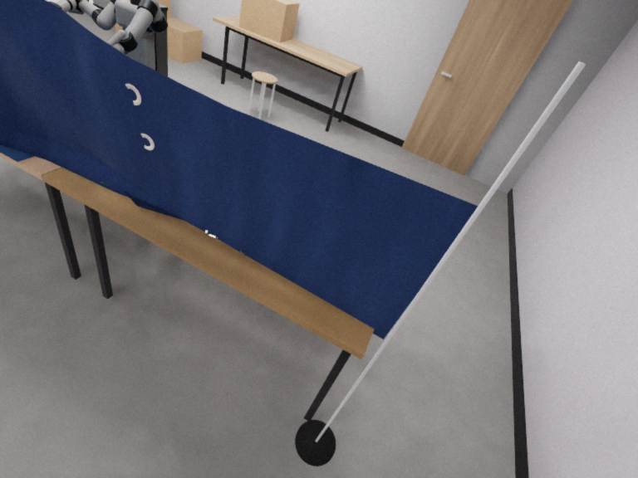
(1) what depth is point (x=233, y=282) at
Give it in metres. Round it.
Solution: It's 1.3 m away.
(2) I'd like the distance from the camera to point (x=189, y=422). Give it in metres. Round it.
Solution: Point (x=189, y=422) sits about 1.6 m away.
(3) Is point (x=144, y=334) in front of point (x=58, y=418), as seen from the camera?
Solution: no
(4) Please verify whether the lens is less than 5 m from point (x=268, y=334).
Solution: yes
(5) distance from camera to point (x=265, y=393), in metres? Round it.
Solution: Around 1.8 m.
(6) What depth would a depth sensor at the camera report for point (x=247, y=412), in metres? Round it.
Solution: Estimated at 1.7 m.
